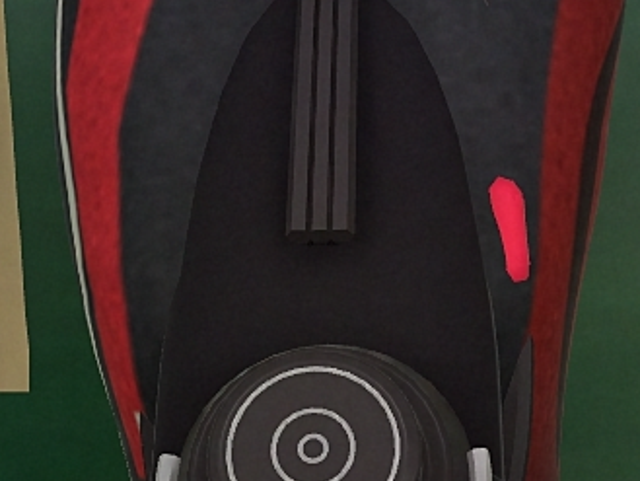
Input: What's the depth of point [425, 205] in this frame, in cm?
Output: About 15.7 cm.
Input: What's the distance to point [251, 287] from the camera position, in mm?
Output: About 151 mm.
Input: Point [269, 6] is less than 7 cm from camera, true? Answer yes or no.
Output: No.
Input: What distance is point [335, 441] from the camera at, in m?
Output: About 0.123 m.
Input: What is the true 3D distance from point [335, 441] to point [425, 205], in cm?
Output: About 4.4 cm.
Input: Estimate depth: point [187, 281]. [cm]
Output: About 15.9 cm.
